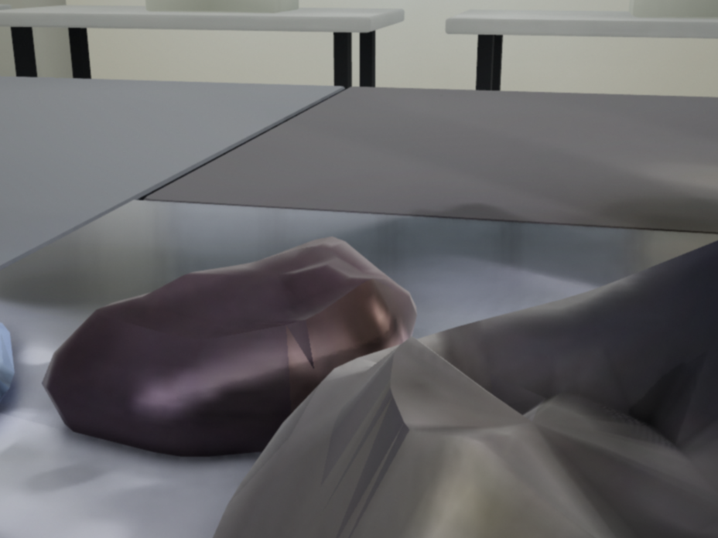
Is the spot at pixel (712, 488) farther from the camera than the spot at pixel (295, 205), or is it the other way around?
The spot at pixel (295, 205)

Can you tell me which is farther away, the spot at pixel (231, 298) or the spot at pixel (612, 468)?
The spot at pixel (231, 298)

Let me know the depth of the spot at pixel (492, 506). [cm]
11.3 cm

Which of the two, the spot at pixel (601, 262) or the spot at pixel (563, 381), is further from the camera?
The spot at pixel (601, 262)

